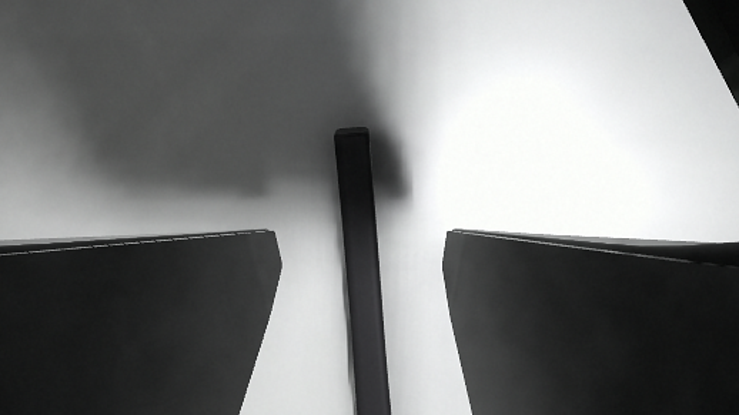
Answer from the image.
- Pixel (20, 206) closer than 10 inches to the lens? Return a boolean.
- True
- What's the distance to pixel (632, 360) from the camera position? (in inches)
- 1.0 inches.
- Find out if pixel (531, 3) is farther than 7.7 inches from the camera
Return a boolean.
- False
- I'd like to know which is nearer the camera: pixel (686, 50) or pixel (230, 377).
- Pixel (230, 377).
